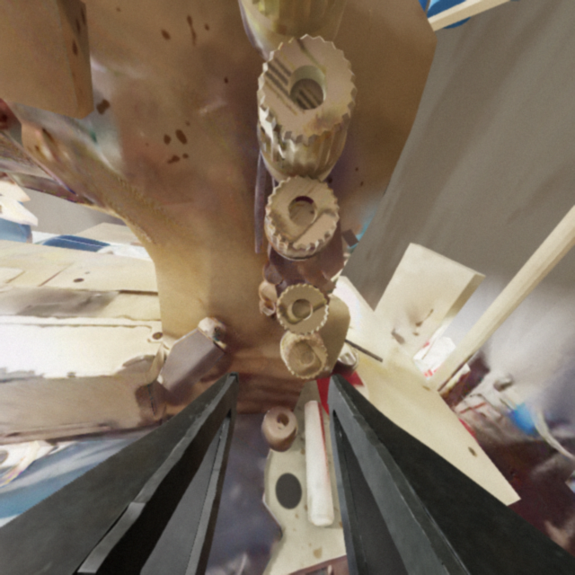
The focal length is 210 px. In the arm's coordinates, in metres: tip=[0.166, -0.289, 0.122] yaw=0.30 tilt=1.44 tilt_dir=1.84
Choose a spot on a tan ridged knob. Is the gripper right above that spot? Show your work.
Tan ridged knob: pixel (311, 360)
Going straight down, the gripper lands at: (237, 517)
Gap right in the image ~ 0.020 m
Gap up in the image ~ 0.030 m
Image right, in the arm's axes = (cos(yaw), sin(yaw)) = (cos(0.30), sin(0.30)) = (0.955, 0.296)
Image up, in the arm's axes = (-sin(yaw), cos(yaw)) = (-0.296, 0.955)
Move = gap right * image right + gap up * image up = 0.020 * (0.955, 0.296) + 0.030 * (-0.296, 0.955) = (0.010, 0.035) m
Target = tip + move = (0.166, -0.289) + (0.010, 0.035) = (0.176, -0.254) m
Length of the move = sqrt(0.010**2 + 0.035**2) = 0.036 m
Lined up (within 0.02 m)? 0.036 >= 0.02, so no
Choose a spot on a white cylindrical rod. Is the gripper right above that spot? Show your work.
White cylindrical rod: pixel (316, 477)
Going straight down, the gripper lands at: (237, 517)
Gap right in the image ~ 0.066 m
Gap up in the image ~ 0.027 m
Image right, in the arm's axes = (cos(yaw), sin(yaw)) = (cos(0.30), sin(0.30)) = (0.955, 0.296)
Image up, in the arm's axes = (-sin(yaw), cos(yaw)) = (-0.296, 0.955)
Move = gap right * image right + gap up * image up = 0.066 * (0.955, 0.296) + 0.027 * (-0.296, 0.955) = (0.055, 0.045) m
Target = tip + move = (0.166, -0.289) + (0.055, 0.045) = (0.221, -0.244) m
Length of the move = sqrt(0.055**2 + 0.045**2) = 0.071 m
Lined up (within 0.02 m)? 0.071 >= 0.02, so no
